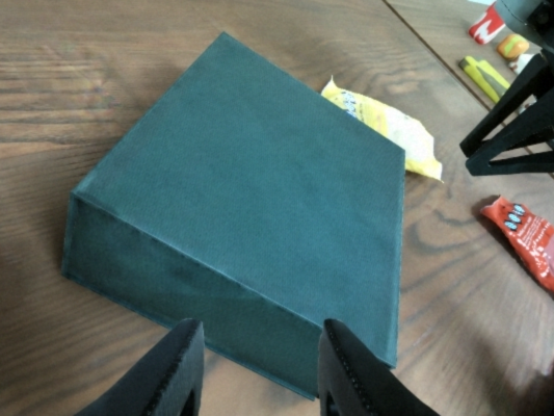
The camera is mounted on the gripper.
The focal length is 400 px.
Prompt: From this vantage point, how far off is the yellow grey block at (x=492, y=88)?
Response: About 80.0 cm

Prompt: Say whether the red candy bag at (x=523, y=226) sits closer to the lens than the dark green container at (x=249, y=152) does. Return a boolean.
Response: False

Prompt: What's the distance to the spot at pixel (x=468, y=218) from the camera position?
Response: About 50.5 cm

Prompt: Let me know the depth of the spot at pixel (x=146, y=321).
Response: About 24.5 cm

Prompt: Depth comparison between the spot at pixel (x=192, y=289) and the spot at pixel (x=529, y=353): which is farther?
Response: The spot at pixel (x=529, y=353)

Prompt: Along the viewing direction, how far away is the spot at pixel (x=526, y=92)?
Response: About 29.0 cm

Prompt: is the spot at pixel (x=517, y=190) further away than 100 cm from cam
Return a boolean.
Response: False

